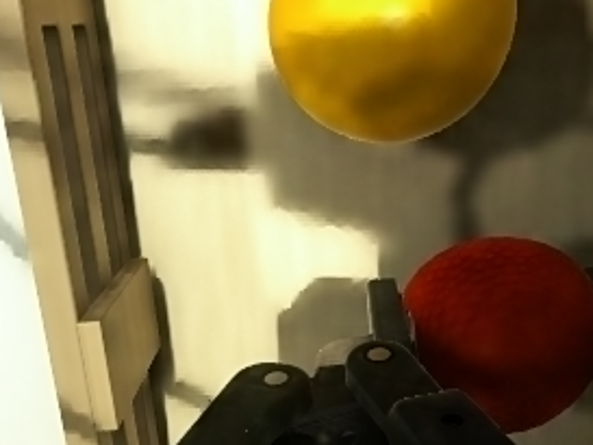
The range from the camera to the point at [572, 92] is 20 cm.
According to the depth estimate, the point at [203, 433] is 10 cm from the camera.
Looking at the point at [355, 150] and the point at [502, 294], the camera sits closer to the point at [502, 294].
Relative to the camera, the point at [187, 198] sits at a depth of 21 cm.
